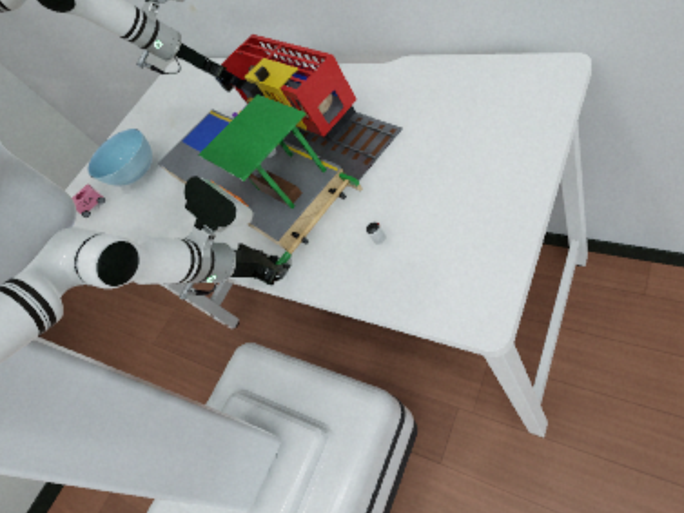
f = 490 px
the blue bowl at (129, 156) or pixel (361, 71) in front = pixel (361, 71)
pixel (303, 15) to the blue bowl at (129, 156) dist = 0.56 metres
pixel (142, 506) distance to camera = 1.68 metres
measured distance pixel (142, 506) to pixel (48, 412) = 1.13 metres
distance pixel (44, 13) to pixel (361, 71) = 1.15 metres
